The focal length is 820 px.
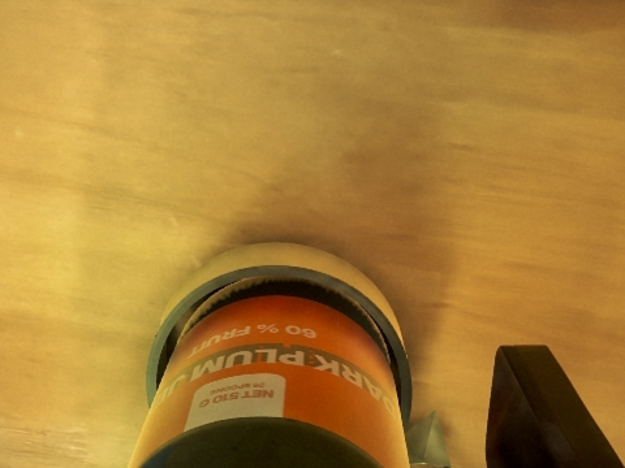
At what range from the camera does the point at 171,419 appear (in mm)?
185

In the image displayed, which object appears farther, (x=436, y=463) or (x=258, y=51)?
(x=436, y=463)

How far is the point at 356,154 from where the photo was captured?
0.25 m

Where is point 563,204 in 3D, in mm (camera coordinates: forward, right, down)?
(257, 78, -9)

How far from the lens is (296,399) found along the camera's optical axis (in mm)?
181

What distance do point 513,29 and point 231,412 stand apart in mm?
141

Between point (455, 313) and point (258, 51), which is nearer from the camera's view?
point (258, 51)

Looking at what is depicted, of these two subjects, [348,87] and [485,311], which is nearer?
[348,87]

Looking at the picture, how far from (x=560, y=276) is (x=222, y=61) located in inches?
4.97

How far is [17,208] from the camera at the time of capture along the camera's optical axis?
0.847ft

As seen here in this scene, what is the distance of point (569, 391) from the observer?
0.344ft

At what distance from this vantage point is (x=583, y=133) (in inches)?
9.83

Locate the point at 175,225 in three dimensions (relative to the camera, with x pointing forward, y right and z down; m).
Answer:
(0.259, -0.044, -0.003)

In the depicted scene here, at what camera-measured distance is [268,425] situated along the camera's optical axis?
0.556 ft

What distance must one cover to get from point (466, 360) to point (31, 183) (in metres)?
0.15

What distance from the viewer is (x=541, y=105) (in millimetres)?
247

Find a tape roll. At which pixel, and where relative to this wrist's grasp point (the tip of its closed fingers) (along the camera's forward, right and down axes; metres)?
[218,273], offset (0.112, -0.011, -0.006)
